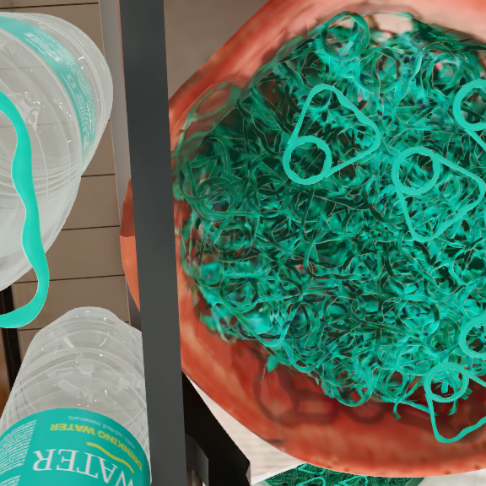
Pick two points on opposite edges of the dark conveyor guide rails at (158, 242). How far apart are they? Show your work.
Actual size ≈ 1.9 cm
Opposite edges: (135, 244), (175, 241)
Apparent size = √((175 - 135)² + (244 - 241)²) = 40 px
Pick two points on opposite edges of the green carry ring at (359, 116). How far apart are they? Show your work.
Actual size ≈ 6.3 cm
Opposite edges: (289, 177), (355, 106)
Apparent size = √((355 - 289)² + (177 - 106)²) = 97 px
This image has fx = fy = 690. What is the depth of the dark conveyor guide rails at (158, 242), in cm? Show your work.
Depth = focal length × actual size / apparent size = 690 × 1.9 / 40 = 32.8 cm
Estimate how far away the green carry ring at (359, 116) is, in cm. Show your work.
Depth = focal length × actual size / apparent size = 690 × 6.3 / 97 = 44.8 cm
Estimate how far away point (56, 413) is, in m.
0.372
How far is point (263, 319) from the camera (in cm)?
56.8
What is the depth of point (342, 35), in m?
0.480
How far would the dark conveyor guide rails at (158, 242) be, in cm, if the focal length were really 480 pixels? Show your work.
Depth = focal length × actual size / apparent size = 480 × 1.9 / 40 = 22.8 cm
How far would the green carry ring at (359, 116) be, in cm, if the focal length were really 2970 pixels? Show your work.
Depth = focal length × actual size / apparent size = 2970 × 6.3 / 97 = 192.9 cm
